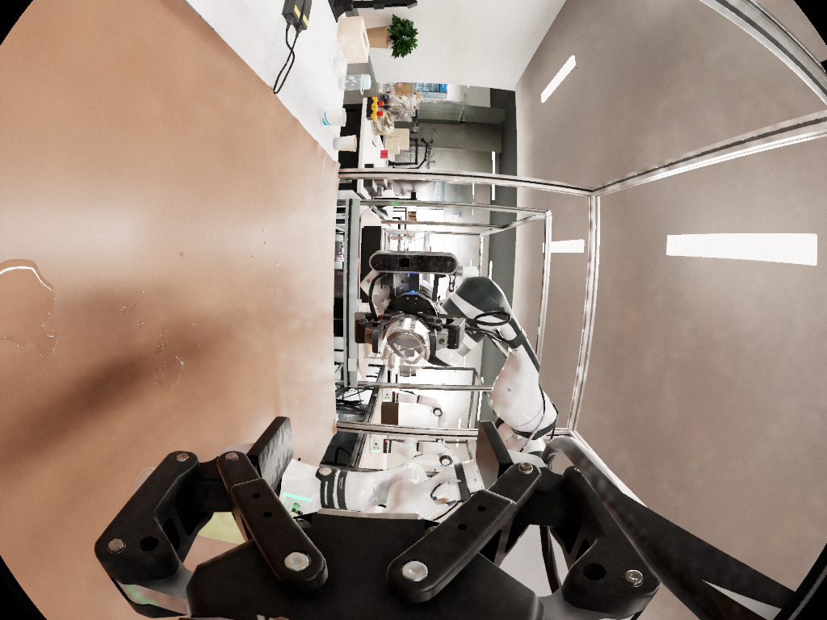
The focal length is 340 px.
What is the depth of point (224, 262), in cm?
55.9
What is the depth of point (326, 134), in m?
1.14
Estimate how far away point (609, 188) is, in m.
1.16
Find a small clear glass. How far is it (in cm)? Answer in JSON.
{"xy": [399, 340], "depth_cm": 28.7}
